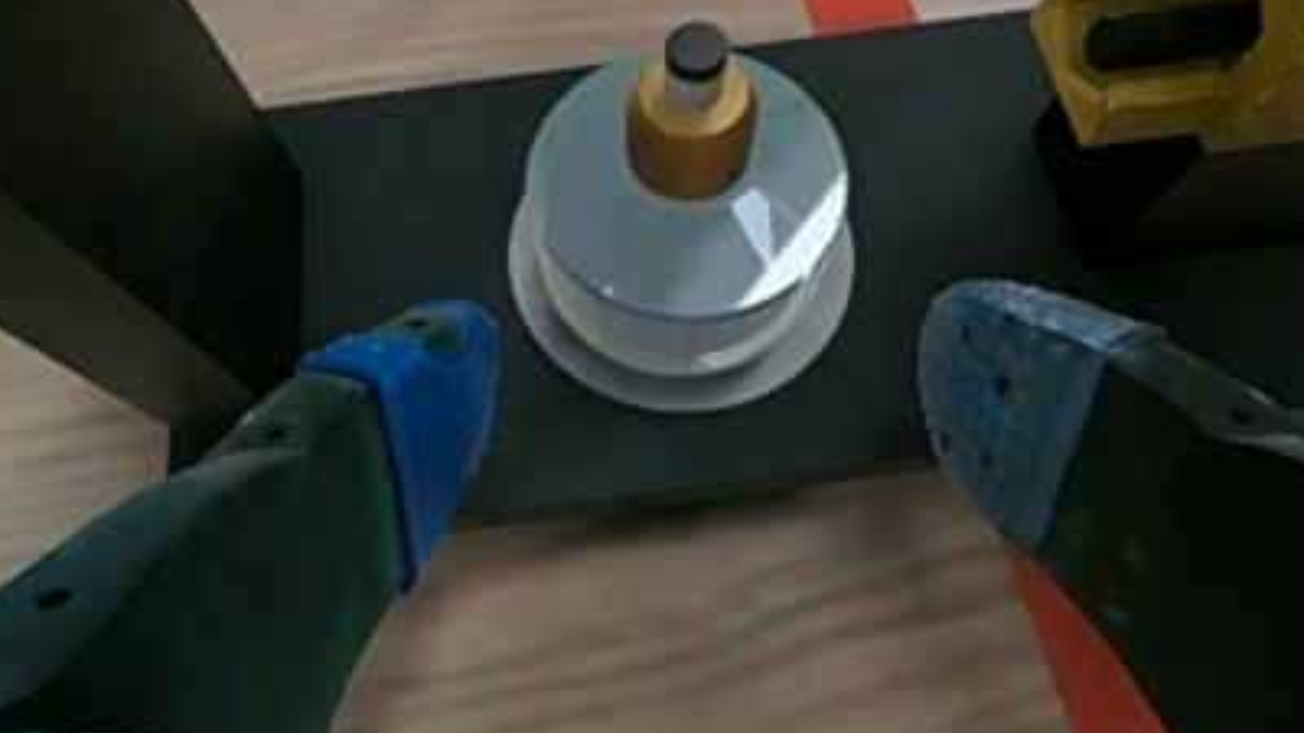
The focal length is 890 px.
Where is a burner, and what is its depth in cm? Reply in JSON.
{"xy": [660, 229], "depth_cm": 11.2}
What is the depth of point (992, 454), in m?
0.10
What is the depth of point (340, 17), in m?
0.18
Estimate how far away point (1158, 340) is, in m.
0.09
